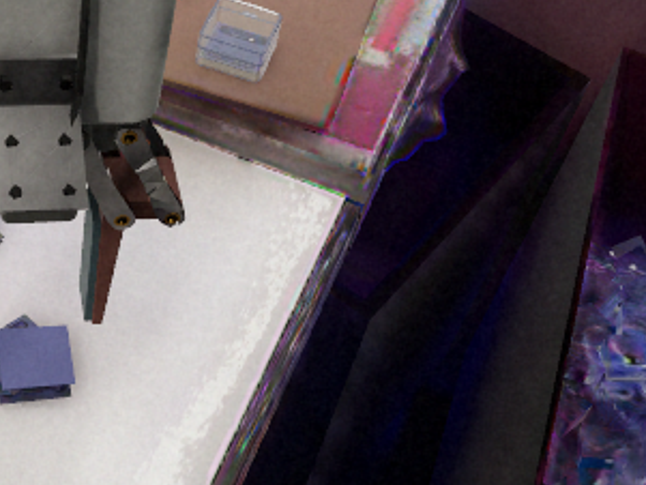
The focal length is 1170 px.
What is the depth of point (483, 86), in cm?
126.7
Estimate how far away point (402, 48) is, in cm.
66.4
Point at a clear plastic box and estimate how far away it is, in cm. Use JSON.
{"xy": [224, 31], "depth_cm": 61.6}
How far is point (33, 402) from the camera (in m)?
0.516
